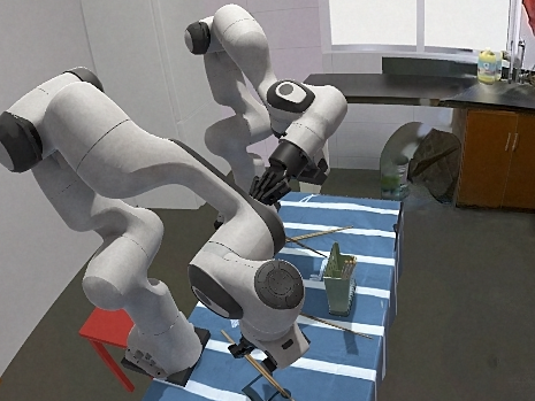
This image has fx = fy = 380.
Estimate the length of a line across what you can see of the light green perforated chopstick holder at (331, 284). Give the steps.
True size ≈ 15.9 cm
Edges: (331, 310), (344, 255)
Apparent size = √((344 − 331)² + (310 − 255)²) = 57 px
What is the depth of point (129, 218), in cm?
68.0
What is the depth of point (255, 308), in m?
0.50
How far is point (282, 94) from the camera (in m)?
0.78
